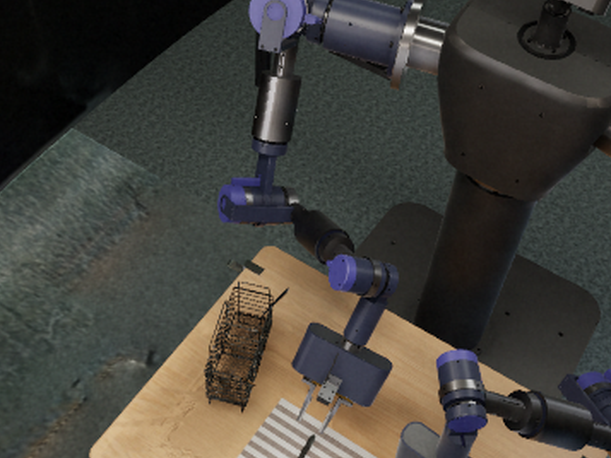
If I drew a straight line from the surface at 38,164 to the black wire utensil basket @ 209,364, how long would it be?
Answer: 1.45 m.
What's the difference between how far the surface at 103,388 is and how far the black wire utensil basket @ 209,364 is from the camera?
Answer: 0.74 m.
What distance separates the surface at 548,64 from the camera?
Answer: 1.41 m.
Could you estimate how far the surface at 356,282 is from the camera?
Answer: 1.49 m.
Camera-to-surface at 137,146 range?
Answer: 2.97 m.
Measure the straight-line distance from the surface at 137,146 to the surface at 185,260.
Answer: 0.49 m.
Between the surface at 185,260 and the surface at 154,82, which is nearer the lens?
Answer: The surface at 185,260.
